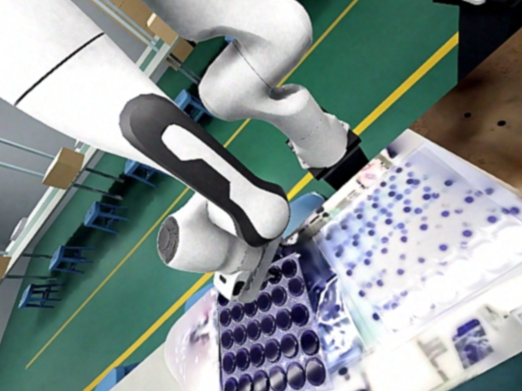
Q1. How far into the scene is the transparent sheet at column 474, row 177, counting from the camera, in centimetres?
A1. 45.1 centimeters

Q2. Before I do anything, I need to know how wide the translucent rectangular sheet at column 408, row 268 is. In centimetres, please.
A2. 31.3 centimeters

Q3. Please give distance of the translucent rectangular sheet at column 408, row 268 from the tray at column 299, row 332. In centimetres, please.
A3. 28.6 centimeters

